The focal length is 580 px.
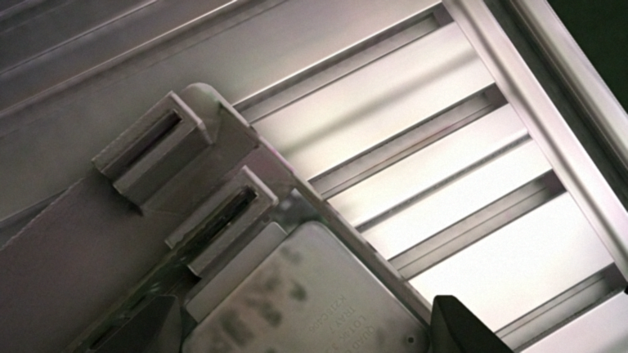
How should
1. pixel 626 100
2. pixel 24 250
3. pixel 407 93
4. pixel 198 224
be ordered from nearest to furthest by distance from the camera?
pixel 198 224
pixel 24 250
pixel 407 93
pixel 626 100

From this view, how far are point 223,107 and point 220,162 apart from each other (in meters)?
0.021

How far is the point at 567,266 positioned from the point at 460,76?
8.2 cm

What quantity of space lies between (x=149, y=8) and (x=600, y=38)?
1.128 m

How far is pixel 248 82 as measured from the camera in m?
0.228

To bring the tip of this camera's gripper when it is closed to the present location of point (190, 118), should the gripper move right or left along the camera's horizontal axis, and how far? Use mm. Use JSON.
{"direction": "left", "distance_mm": 38}

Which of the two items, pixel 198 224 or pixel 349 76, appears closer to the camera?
pixel 198 224

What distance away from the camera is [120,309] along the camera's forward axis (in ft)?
0.574

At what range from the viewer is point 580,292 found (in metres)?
0.221

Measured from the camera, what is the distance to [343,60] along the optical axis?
24.3cm

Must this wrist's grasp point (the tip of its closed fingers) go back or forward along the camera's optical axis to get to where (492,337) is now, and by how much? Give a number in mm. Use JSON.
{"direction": "back", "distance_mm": 19}

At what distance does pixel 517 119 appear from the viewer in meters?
0.225

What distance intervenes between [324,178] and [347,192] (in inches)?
0.67

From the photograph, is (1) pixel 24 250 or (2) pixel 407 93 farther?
(2) pixel 407 93

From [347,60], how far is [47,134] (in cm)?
12.2

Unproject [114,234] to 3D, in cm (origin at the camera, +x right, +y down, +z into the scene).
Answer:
(-7.0, 2.0, 20.6)

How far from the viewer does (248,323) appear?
4.93 inches

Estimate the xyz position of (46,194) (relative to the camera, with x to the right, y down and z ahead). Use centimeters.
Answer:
(-9.9, 0.7, 21.6)

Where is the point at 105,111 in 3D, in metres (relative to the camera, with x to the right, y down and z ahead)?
(-0.081, -0.025, 0.224)

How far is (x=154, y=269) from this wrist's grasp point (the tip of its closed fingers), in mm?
67

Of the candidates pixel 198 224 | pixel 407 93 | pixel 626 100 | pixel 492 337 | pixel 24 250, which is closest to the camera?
pixel 492 337

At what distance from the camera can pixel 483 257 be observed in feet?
0.695

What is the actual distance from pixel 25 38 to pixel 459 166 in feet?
0.583

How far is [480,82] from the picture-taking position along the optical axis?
0.228m

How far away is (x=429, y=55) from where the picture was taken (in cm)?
23.1

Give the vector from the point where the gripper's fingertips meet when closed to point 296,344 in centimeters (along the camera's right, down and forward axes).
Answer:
(-0.1, 0.7, 0.1)

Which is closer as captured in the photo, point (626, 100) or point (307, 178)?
point (307, 178)
